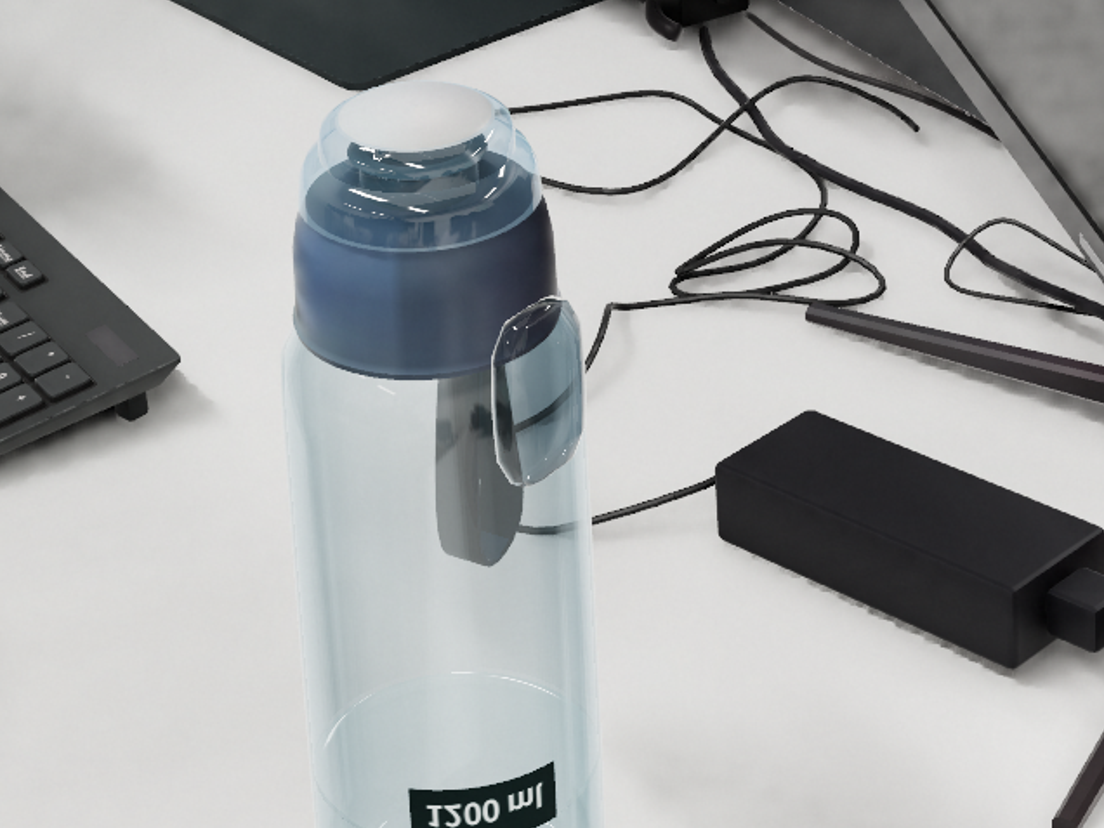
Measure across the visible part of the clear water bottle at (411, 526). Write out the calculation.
Actual size: about 8.4 cm
Edge pixels: (292, 532), (591, 519)
Size in pixels = sqrt((591 - 292)^2 + (532 - 519)^2) = 299 px
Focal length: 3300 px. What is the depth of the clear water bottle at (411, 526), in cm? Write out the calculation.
Distance = focal length * actual size / size in pixels = 3300 * 8.4 / 299 = 92.7 cm
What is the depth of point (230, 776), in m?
1.06
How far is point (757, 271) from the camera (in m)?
1.35
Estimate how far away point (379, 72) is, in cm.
152.2
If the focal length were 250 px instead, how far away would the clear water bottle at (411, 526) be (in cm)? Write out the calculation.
Distance = focal length * actual size / size in pixels = 250 * 8.4 / 299 = 7.0 cm
